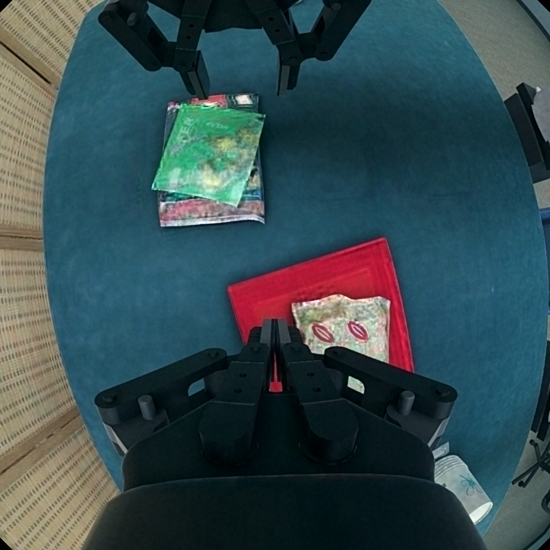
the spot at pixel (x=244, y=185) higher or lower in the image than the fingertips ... Higher.
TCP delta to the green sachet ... Left by 6 centimeters; up by 13 centimeters; forward by 9 centimeters.
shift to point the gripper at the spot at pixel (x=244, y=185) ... Left by 3 centimeters; up by 10 centimeters.
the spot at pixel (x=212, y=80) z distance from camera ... 24 centimeters.
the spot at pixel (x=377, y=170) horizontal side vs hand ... Right.
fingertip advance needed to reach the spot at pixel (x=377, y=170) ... 12 centimeters.
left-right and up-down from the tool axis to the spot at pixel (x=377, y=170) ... Right by 11 centimeters; up by 13 centimeters.
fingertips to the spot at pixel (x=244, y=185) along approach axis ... 9 centimeters.
